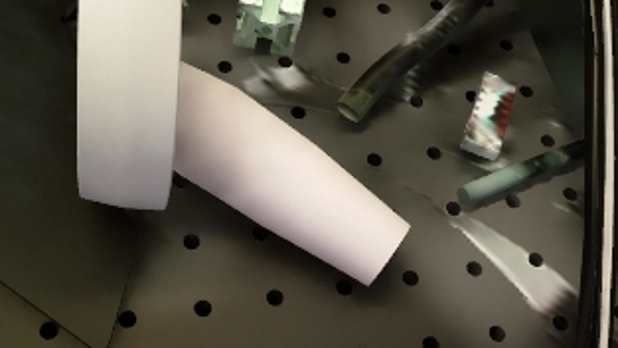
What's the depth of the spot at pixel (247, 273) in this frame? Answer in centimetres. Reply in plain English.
25.8 centimeters.
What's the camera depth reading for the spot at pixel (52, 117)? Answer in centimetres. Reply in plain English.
Around 27.1 centimeters.
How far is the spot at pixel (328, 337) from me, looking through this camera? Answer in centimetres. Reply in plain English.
It's 25.2 centimeters away.
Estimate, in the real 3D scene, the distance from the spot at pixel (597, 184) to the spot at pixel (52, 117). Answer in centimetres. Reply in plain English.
18.7 centimeters
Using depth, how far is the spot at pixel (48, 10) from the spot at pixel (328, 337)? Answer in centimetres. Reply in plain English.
Estimated: 17.1 centimeters.
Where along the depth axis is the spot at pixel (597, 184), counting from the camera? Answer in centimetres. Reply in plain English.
21.2 centimeters.
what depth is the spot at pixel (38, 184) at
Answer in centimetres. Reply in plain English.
Its depth is about 25.6 centimeters.
